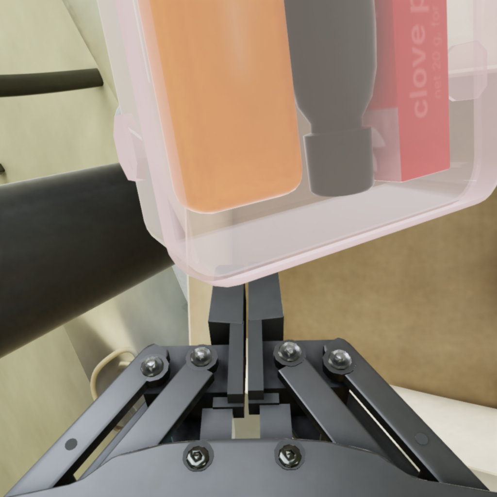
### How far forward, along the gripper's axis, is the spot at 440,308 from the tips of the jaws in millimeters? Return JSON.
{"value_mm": 108}

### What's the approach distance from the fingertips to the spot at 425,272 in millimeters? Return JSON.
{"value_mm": 121}

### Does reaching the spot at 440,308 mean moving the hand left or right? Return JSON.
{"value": "right"}

